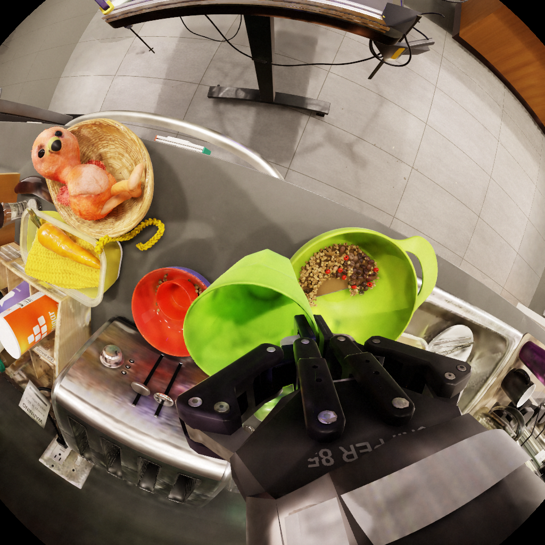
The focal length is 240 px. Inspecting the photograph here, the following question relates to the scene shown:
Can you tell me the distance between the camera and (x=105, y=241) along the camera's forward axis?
0.277m

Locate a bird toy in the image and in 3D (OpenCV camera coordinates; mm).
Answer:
[59, 165], at (-288, -145, 219)

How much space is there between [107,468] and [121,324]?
0.277 metres

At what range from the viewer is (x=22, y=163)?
0.977ft

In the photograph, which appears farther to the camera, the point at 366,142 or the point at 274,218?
the point at 366,142

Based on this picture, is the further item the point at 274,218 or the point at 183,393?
the point at 274,218

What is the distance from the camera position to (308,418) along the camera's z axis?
0.064m

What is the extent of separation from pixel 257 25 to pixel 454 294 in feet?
2.520

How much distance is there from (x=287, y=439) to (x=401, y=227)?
1349mm

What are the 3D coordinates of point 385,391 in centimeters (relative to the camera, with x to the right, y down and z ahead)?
(3.9, 4.1, 7.1)

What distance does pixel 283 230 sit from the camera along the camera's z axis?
0.349 metres

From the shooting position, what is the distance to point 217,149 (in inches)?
42.48

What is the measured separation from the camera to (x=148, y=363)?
12.94 inches

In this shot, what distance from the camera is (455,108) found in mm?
942

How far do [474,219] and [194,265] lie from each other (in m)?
1.630

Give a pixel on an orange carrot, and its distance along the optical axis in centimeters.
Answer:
[62, 242], 26.5 centimeters

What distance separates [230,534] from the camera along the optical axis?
11.00 inches

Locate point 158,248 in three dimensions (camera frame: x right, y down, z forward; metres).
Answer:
(-0.180, -0.038, 0.358)

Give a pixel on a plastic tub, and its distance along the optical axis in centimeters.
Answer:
(107, 269), 31.2 centimeters

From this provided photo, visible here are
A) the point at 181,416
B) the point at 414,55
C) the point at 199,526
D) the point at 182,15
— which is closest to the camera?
the point at 181,416
